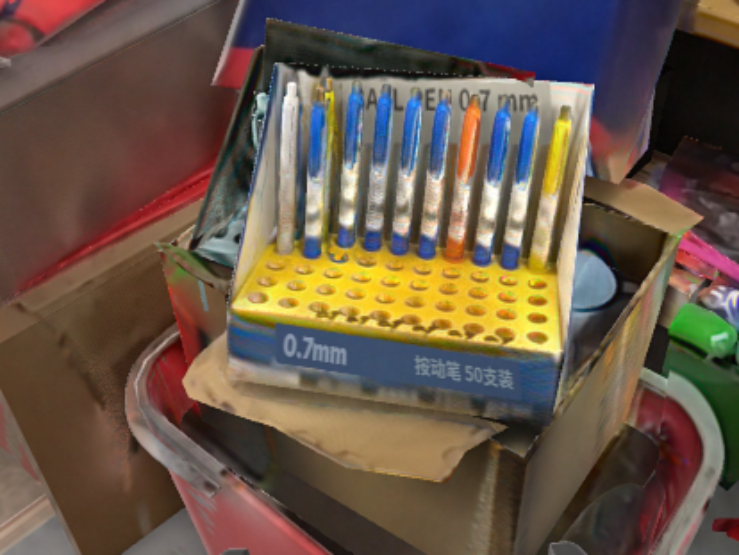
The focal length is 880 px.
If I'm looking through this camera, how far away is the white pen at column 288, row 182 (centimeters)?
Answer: 48.4
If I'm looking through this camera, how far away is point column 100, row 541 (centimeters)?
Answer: 83.8
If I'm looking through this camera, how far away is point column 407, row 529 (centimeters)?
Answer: 59.5
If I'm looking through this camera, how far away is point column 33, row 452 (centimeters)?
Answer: 72.0
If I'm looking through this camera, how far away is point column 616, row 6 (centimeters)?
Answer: 49.0
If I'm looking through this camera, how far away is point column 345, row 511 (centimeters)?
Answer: 62.8
